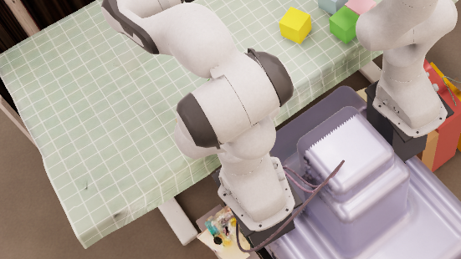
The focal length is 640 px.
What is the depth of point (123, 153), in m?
1.826
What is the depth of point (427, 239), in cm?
199.4
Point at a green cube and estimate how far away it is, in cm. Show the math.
Location: (340, 24)
Edges: (335, 36), (353, 12)
Apparent span = sqrt((353 - 335)^2 + (36 - 12)^2) = 30 px
Physical span: about 9.7 cm
Distance from the camera = focal length * physical span / apparent span = 640 * 9.7 / 30 = 206.9 cm
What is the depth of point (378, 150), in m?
1.751
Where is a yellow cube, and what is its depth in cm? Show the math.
Location: (296, 31)
Edges: (288, 39), (302, 11)
Apparent span = sqrt((302 - 288)^2 + (39 - 11)^2) = 31 px
Physical span: about 9.8 cm
Distance from the camera = focal length * physical span / apparent span = 640 * 9.8 / 31 = 202.3 cm
